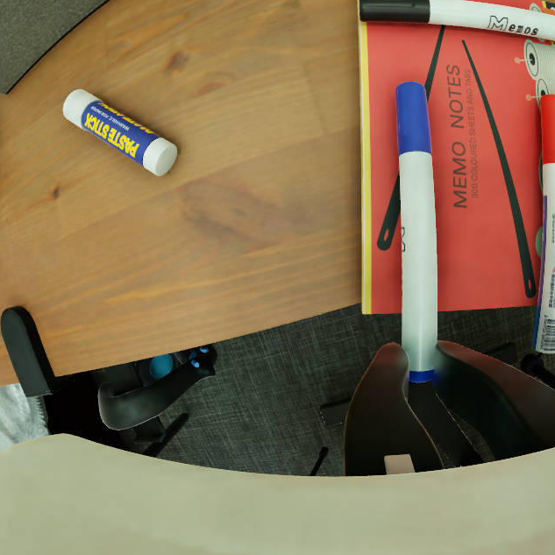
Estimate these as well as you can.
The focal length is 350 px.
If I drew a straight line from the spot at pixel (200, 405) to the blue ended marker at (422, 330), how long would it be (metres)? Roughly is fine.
Roughly 1.05 m in a straight line.

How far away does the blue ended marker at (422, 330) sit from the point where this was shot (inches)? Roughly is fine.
Roughly 5 in.

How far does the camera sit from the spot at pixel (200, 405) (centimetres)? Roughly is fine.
The depth is 106 cm.

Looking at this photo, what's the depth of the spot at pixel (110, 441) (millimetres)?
Approximately 1015 mm.

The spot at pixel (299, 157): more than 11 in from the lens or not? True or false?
false

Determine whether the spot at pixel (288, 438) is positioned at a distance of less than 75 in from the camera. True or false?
true

